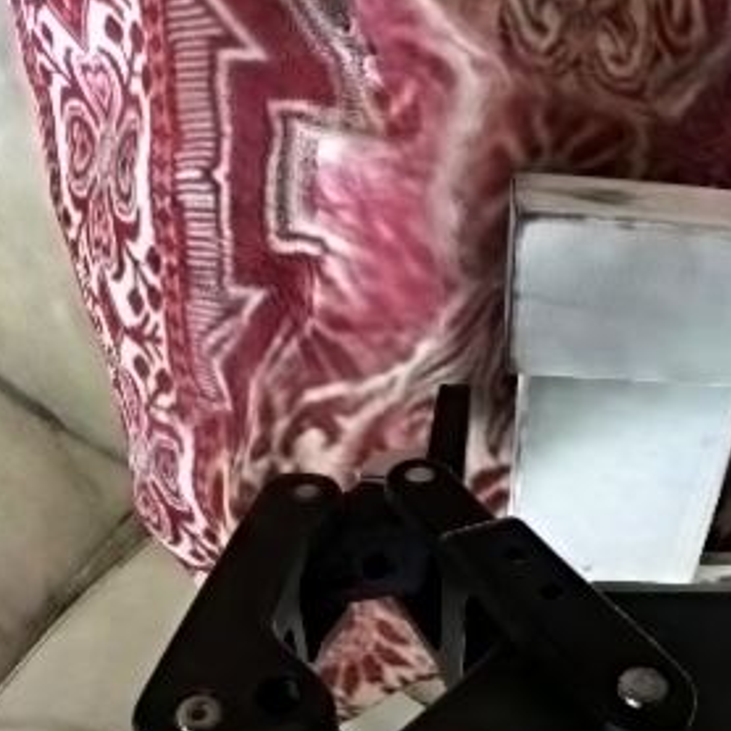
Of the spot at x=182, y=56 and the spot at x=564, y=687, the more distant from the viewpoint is the spot at x=182, y=56.
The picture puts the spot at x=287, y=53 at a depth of 0.135 m.
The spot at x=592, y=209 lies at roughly 0.115 m from the camera.
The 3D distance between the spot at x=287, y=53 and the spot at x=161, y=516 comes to 0.145 m.
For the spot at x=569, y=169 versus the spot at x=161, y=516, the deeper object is the spot at x=161, y=516.
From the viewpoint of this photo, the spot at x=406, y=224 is 0.150 m away.
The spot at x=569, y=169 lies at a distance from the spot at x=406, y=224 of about 0.037 m.
